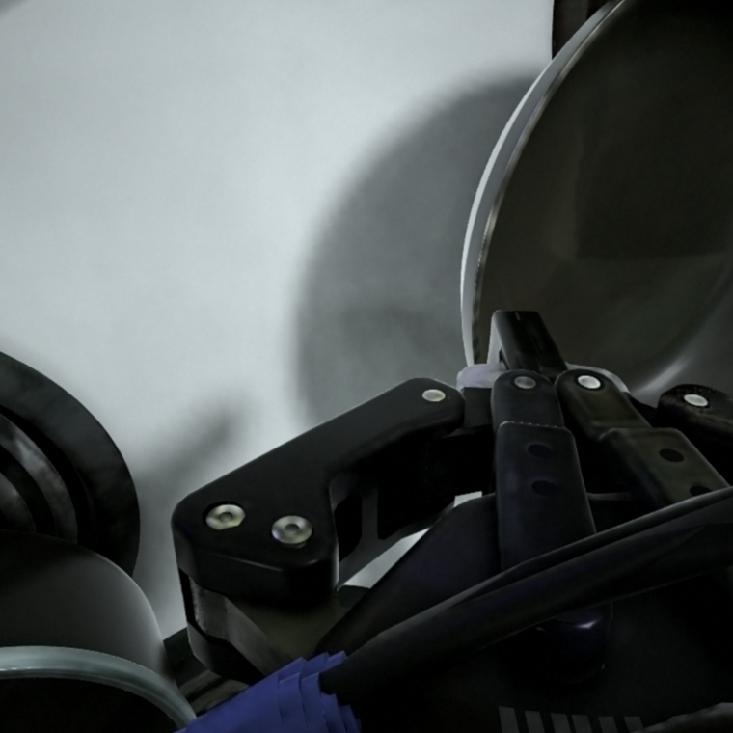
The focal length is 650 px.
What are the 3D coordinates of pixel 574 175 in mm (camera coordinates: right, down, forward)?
(77, -70, 239)

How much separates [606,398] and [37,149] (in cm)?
17.6

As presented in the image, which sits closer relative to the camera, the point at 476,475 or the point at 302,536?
the point at 302,536

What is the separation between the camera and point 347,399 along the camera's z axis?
290 millimetres

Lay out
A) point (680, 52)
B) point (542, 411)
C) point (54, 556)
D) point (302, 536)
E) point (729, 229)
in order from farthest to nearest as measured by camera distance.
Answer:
point (729, 229) → point (680, 52) → point (54, 556) → point (542, 411) → point (302, 536)

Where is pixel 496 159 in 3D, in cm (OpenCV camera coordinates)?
(3.9, -6.2, 19.4)

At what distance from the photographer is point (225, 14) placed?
0.668 ft

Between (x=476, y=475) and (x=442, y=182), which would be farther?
(x=442, y=182)

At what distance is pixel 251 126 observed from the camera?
0.221 meters

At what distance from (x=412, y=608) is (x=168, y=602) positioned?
0.242m

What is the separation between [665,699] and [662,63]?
0.767 ft

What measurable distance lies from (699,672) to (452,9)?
233mm

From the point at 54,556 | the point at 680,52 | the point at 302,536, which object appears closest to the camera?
the point at 302,536

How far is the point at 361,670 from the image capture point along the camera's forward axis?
65 millimetres

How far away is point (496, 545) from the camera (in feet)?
0.293

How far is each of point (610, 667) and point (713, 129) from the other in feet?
0.834

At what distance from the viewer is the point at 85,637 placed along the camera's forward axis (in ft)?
0.630

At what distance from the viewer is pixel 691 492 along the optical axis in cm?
9.0

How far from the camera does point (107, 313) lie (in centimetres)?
22.5

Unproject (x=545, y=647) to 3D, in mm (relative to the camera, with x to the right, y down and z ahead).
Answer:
(20, 31, 71)

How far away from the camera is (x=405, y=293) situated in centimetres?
28.0

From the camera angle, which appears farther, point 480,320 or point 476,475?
point 480,320

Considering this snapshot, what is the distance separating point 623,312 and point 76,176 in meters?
0.220
